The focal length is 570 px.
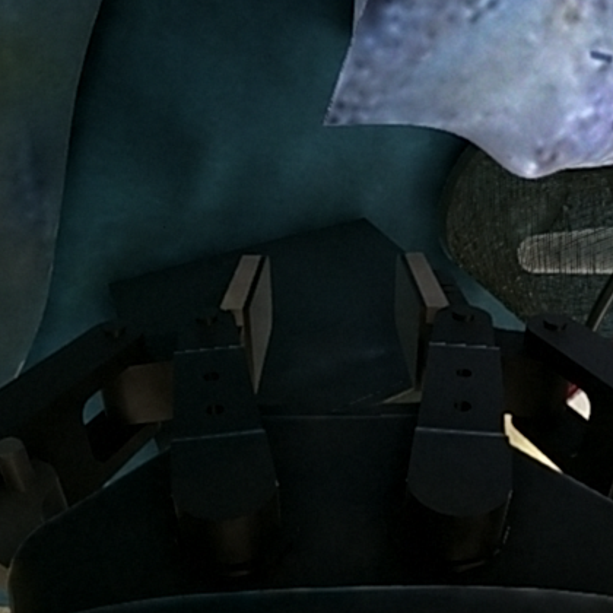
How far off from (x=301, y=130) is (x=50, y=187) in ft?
0.292

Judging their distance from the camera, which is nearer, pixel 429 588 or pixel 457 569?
pixel 429 588

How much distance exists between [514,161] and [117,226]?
132mm

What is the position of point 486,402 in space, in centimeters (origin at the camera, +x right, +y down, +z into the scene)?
(2.6, 1.4, 7.9)

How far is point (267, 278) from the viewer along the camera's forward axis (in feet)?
0.508

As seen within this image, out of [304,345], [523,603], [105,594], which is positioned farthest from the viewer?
[304,345]

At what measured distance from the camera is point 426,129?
0.717 ft

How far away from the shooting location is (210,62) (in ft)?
0.548

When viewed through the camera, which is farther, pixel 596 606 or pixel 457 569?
pixel 457 569

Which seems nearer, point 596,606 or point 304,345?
point 596,606

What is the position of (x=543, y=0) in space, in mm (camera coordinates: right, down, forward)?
(47, -59, 95)

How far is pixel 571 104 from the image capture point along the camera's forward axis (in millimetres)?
106

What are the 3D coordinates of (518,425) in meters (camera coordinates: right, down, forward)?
(0.045, 0.026, 0.115)

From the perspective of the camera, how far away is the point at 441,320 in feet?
0.372

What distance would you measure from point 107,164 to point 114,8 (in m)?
0.050

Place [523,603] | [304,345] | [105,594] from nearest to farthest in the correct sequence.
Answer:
[523,603] → [105,594] → [304,345]

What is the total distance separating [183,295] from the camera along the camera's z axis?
193 mm

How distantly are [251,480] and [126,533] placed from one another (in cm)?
1.8

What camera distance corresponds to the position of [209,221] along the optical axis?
0.663 feet

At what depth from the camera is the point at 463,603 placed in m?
0.028

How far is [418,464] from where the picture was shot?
0.210 ft

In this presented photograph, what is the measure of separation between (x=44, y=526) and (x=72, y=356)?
0.043 metres
